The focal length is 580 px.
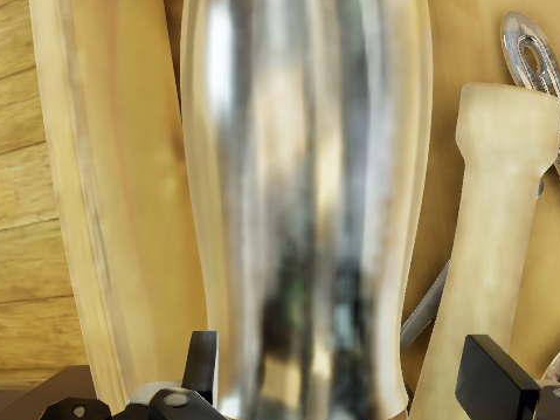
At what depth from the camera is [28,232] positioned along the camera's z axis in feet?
3.156

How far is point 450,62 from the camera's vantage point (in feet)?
0.735

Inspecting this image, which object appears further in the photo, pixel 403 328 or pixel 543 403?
pixel 403 328

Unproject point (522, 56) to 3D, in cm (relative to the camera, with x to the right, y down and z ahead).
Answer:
(9.6, -6.2, 21.0)

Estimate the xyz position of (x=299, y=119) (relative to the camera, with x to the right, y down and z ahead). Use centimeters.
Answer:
(0.5, -2.4, 15.3)

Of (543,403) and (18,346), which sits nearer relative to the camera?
(543,403)

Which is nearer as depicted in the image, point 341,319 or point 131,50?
point 341,319

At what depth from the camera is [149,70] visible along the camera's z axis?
22.3 centimetres

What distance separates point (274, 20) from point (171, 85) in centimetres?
10.2

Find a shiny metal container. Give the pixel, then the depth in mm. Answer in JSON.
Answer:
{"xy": [331, 29], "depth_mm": 151}

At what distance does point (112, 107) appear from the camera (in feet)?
0.621

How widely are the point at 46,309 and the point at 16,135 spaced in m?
0.321

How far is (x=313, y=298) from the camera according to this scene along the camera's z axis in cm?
16.0

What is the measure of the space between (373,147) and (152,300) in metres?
0.096

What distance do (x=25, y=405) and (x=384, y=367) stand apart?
67.3 centimetres

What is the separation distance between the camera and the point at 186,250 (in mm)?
237

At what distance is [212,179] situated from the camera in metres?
0.167

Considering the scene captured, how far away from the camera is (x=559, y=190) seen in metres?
0.220
